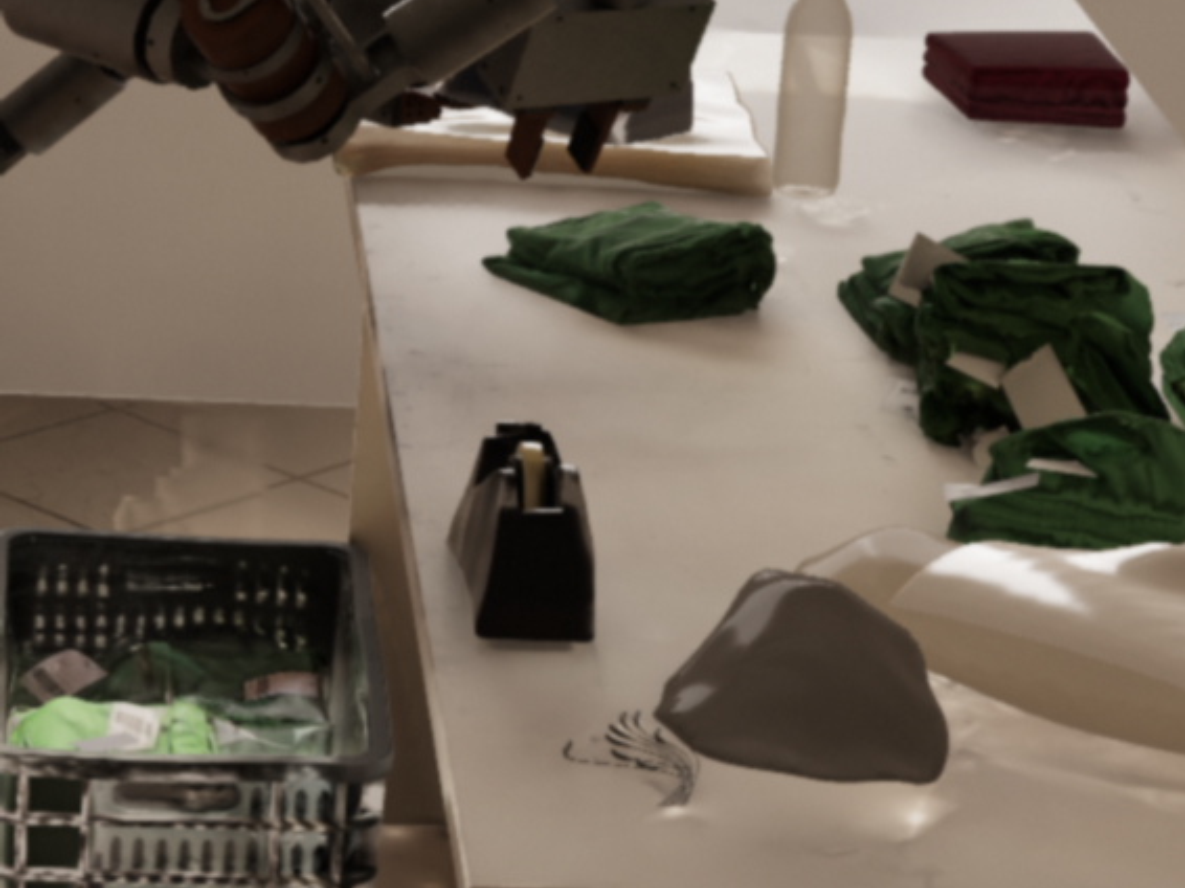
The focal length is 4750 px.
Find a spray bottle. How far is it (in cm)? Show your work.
Position in the image: (815, 19)
Edges: (779, 89), (845, 95)
Apparent size = sqrt((845 - 779)^2 + (95 - 89)^2) = 66 px
Physical size ≈ 5.7 cm
Depth = focal length * physical size / apparent size = 4750 * 5.7 / 66 = 410.2 cm
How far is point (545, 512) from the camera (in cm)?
302.0
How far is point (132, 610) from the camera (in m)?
4.550
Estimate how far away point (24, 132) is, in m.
4.038
